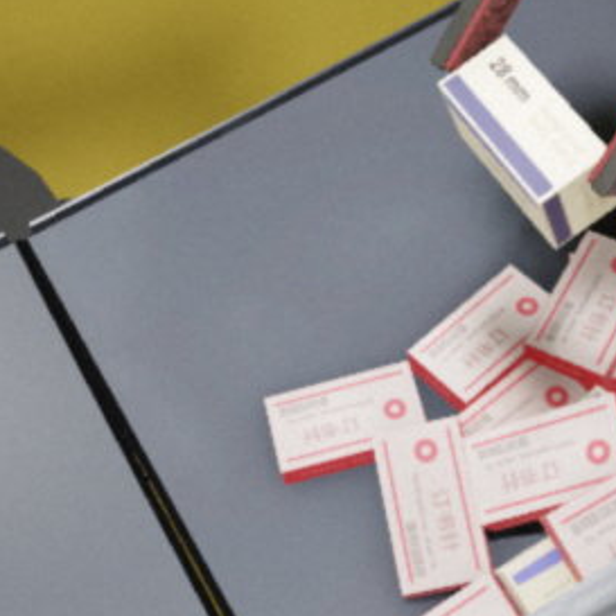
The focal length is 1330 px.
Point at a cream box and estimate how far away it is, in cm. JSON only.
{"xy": [513, 127], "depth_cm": 39.0}
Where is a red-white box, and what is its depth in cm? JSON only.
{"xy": [601, 276], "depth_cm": 60.4}
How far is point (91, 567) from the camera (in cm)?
58.8
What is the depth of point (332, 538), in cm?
58.0
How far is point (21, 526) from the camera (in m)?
0.605
